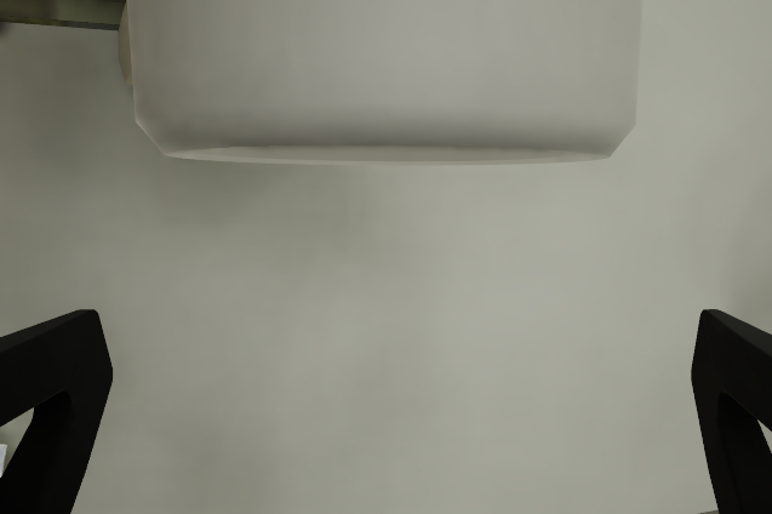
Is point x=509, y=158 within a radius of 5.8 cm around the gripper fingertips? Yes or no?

yes

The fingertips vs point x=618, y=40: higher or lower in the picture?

lower

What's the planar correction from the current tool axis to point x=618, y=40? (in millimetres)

right 33 mm, up 50 mm

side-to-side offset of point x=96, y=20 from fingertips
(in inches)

left 4.4 in

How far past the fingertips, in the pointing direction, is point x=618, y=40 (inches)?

0.2 in

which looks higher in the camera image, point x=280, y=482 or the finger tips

the finger tips

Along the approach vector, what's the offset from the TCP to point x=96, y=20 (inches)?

6.7 in

